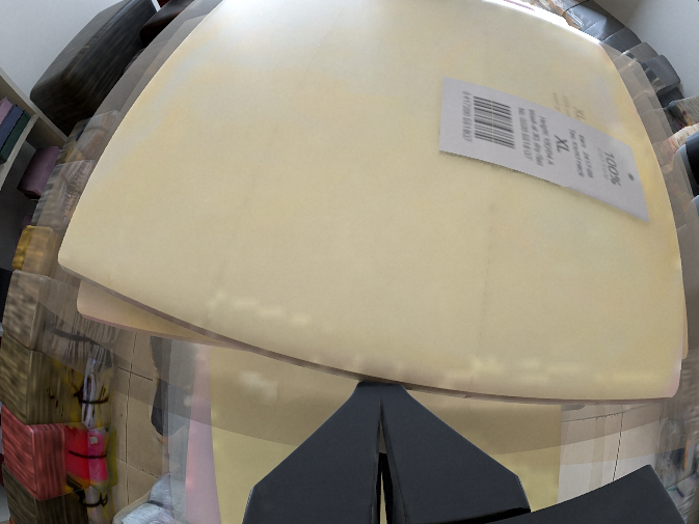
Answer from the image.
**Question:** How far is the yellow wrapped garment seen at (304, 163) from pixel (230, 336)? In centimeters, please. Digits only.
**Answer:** 6.1

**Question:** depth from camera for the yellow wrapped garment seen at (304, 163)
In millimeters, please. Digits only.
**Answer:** 102

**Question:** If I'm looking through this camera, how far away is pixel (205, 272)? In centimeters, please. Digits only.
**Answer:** 9.3

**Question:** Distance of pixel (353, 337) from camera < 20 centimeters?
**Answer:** yes

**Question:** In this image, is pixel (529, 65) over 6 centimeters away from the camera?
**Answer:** yes

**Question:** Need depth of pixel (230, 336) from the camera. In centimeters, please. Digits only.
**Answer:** 8.7

